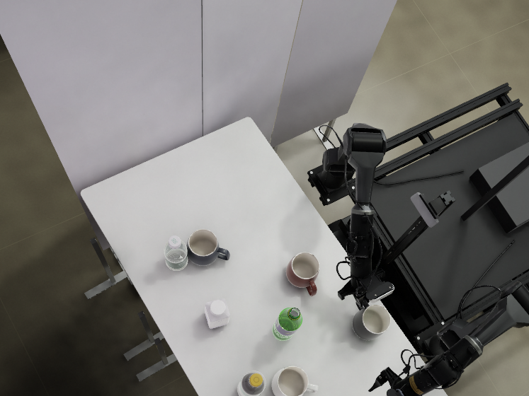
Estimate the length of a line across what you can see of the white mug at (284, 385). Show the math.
Real size ≈ 10.4 cm
Edge pixels: (272, 391), (307, 377)
Size in the image = √((307 - 272)² + (391 - 377)²) = 38 px
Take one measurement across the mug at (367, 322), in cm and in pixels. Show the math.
Real size ≈ 10.9 cm
Edge pixels: (361, 337), (377, 304)
Size in the image = √((377 - 361)² + (337 - 304)²) = 37 px
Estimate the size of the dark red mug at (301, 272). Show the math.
Real size ≈ 10.1 cm
Edge pixels: (300, 287), (304, 252)
Size in the image = √((304 - 300)² + (287 - 252)²) = 35 px
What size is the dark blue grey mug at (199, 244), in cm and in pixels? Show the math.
Real size ≈ 10.0 cm
Edge pixels: (191, 234), (214, 261)
Size in the image = √((214 - 191)² + (261 - 234)²) = 35 px
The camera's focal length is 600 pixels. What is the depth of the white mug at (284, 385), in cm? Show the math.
Distance = focal length · real size / size in the image = 600 · 10.4 / 38 = 164.2 cm
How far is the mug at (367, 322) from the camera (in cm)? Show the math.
Distance = focal length · real size / size in the image = 600 · 10.9 / 37 = 176.8 cm
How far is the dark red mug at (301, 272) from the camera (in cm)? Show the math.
Distance = focal length · real size / size in the image = 600 · 10.1 / 35 = 173.1 cm
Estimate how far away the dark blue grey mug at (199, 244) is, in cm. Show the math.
Distance = focal length · real size / size in the image = 600 · 10.0 / 35 = 171.4 cm
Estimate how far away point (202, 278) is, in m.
1.69
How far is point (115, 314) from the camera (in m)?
2.39
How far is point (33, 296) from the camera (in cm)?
235.0
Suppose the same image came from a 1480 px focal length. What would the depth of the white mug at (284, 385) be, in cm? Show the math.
Distance = focal length · real size / size in the image = 1480 · 10.4 / 38 = 405.1 cm
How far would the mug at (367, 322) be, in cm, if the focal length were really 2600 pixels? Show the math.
Distance = focal length · real size / size in the image = 2600 · 10.9 / 37 = 765.9 cm
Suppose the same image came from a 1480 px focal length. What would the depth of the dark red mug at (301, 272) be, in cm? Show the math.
Distance = focal length · real size / size in the image = 1480 · 10.1 / 35 = 427.1 cm
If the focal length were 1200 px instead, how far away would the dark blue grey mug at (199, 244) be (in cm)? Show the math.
Distance = focal length · real size / size in the image = 1200 · 10.0 / 35 = 342.9 cm
